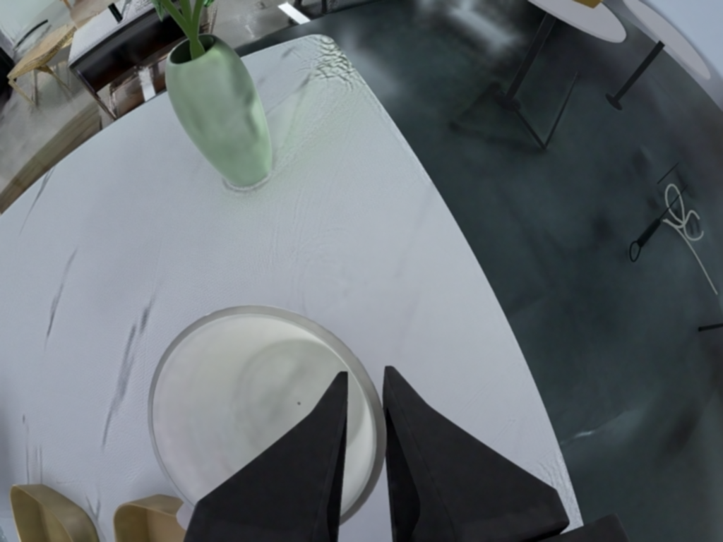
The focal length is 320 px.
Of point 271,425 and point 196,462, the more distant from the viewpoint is point 271,425.
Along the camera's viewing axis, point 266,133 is 206 mm out.
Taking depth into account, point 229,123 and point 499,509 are 204 mm apart.
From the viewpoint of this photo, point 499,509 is 34 mm away.
